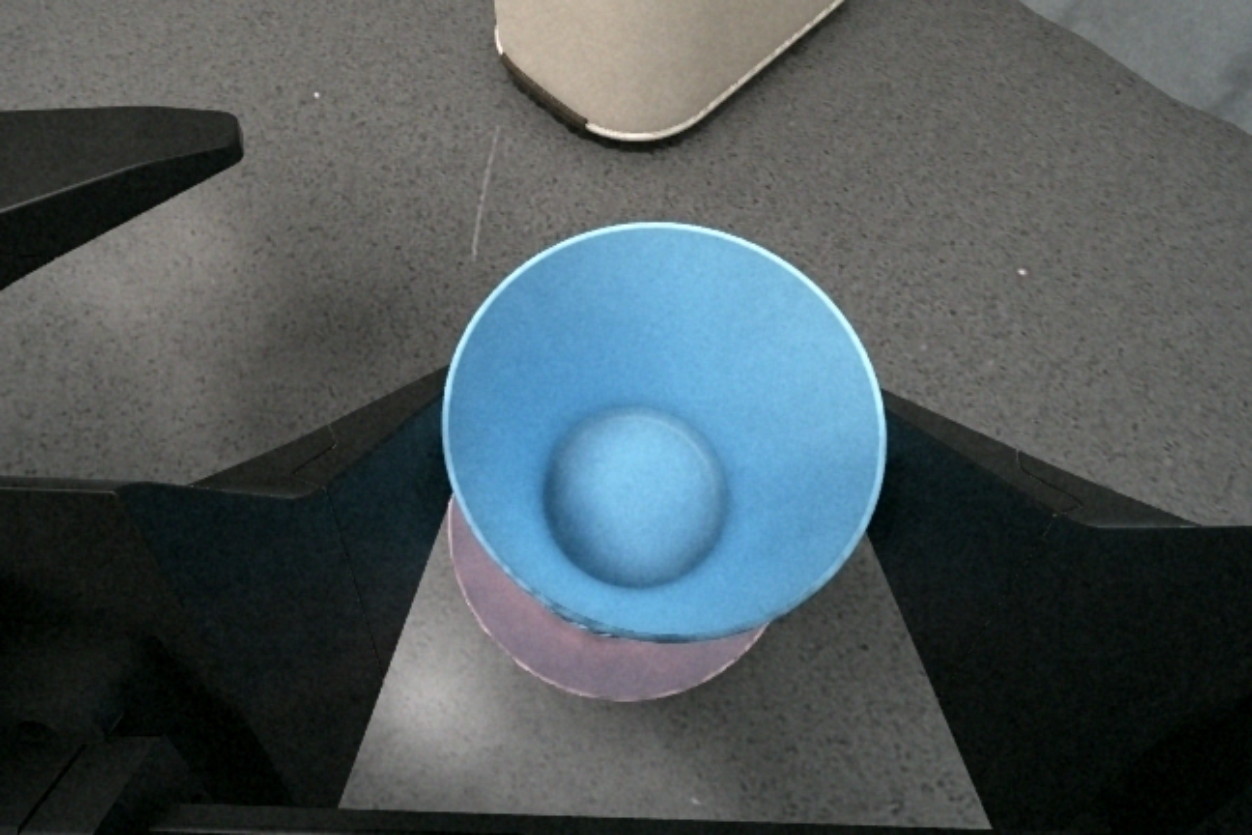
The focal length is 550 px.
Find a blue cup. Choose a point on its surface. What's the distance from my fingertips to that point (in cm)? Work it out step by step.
Where the fingertips would meet: at (642, 395), depth ~ 11.4 cm
Blue cup: at (679, 480), depth ~ 16.7 cm
Ahead = object depth - fingertip depth = 16.7 - 11.4 = 5.3 cm
Right of the fingertips ~ 1.5 cm
Down from the fingertips ~ 2.3 cm
Distance = sqrt(ahead**2 + right**2 + down**2) = sqrt(5.3**2 + 1.5**2 + 2.3**2) = 6.0 cm
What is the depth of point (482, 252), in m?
0.284
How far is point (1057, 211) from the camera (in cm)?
30.1
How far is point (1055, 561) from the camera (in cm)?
6.3
